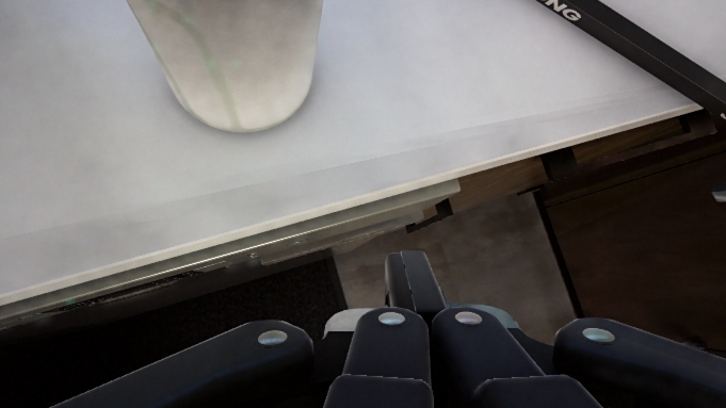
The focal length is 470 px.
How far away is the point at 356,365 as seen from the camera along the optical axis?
62 millimetres

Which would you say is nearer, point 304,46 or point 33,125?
point 304,46

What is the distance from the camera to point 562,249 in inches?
46.84

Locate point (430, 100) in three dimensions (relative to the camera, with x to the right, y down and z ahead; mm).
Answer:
(53, -82, 370)

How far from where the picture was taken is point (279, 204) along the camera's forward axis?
1.104 ft

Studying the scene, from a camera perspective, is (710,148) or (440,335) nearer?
(440,335)

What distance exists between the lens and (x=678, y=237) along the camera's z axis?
32.94 inches

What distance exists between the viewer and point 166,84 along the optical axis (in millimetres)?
339

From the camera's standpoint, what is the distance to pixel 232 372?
0.06 meters

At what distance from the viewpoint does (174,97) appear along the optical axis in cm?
33.8

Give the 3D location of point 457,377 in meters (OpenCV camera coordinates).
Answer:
(0.013, 0.023, 0.062)

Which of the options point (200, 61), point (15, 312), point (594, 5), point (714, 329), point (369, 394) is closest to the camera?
point (369, 394)

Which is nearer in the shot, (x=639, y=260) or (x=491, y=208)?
(x=639, y=260)

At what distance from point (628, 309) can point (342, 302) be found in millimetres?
649

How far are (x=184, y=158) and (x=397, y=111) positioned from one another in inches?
6.30

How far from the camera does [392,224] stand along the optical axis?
1.620ft

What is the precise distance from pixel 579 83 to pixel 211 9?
1.042 feet

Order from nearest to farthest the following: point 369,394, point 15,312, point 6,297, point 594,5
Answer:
point 369,394 < point 6,297 < point 15,312 < point 594,5

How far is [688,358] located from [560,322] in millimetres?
1331

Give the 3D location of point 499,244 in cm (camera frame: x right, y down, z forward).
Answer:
(37.2, 11.0, 127.6)

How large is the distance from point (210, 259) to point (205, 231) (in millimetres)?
46

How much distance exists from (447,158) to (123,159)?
23.4 cm

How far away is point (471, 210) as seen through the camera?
4.203ft
